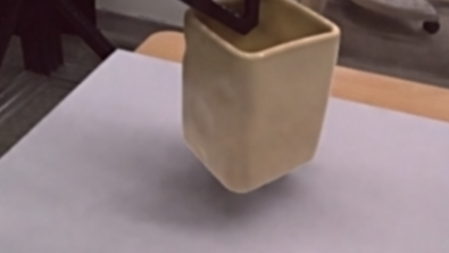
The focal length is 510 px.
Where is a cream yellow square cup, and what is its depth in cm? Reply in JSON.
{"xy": [230, 97], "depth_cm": 29.9}
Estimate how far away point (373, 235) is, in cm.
36.0
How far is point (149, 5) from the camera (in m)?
1.732
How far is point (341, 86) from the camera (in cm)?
56.1
